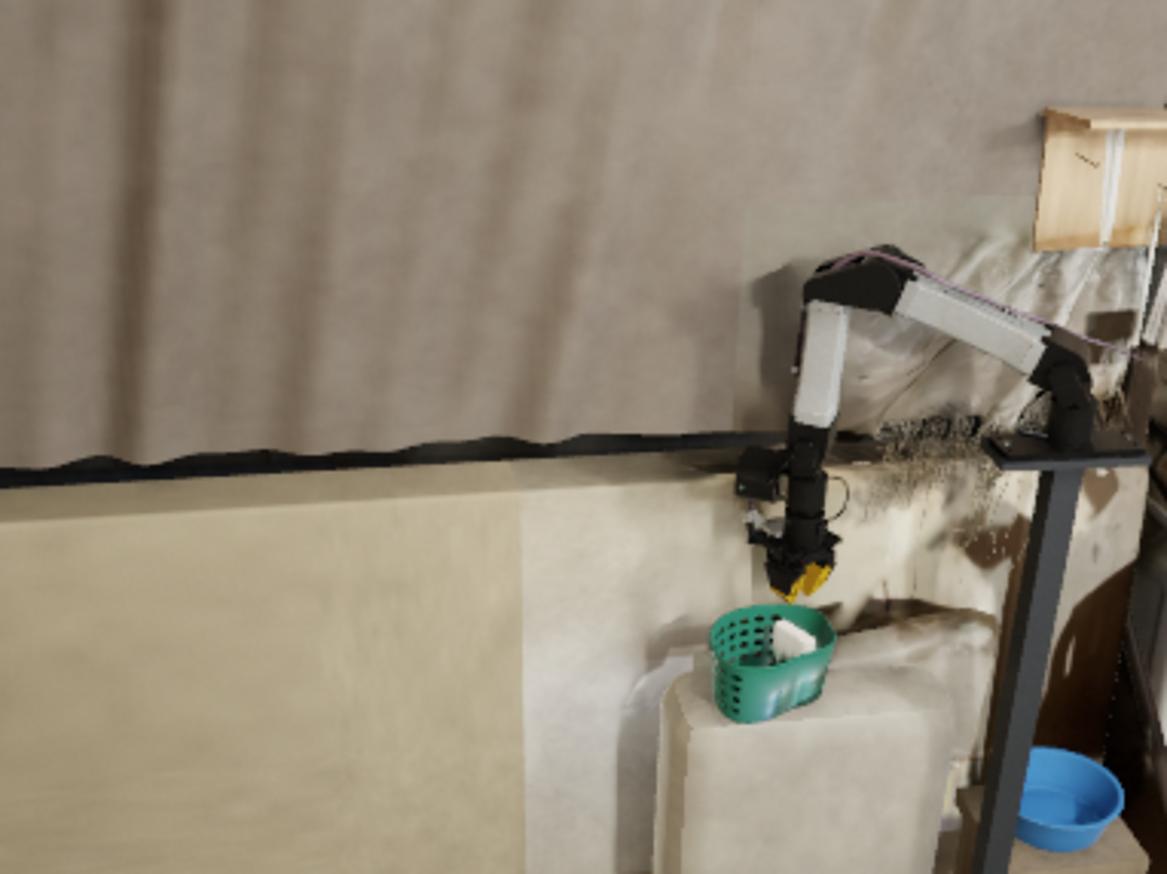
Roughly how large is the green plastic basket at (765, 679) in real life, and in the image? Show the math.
Actual size ≈ 17.3 cm
Edges: (712, 664), (827, 664)
Size in pixels = 827 − 712 = 115 px
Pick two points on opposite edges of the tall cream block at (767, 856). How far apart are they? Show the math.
Actual size ≈ 45.2 cm
Edges: (654, 851), (934, 865)
Size in pixels = √((934 − 654)² + (865 − 851)²) = 280 px
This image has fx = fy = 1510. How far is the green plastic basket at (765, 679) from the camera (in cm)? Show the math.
Depth = focal length × actual size ÷ size in pixels = 1510 × 17.3 ÷ 115 = 227.2 cm
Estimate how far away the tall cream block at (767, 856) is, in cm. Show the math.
Depth = focal length × actual size ÷ size in pixels = 1510 × 45.2 ÷ 280 = 243.8 cm
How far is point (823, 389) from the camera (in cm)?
202.7
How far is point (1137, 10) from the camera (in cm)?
206.2
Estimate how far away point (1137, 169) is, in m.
2.185
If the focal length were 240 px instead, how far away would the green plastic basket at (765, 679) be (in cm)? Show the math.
Depth = focal length × actual size ÷ size in pixels = 240 × 17.3 ÷ 115 = 36.1 cm
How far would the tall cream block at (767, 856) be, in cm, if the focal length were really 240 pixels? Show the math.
Depth = focal length × actual size ÷ size in pixels = 240 × 45.2 ÷ 280 = 38.7 cm
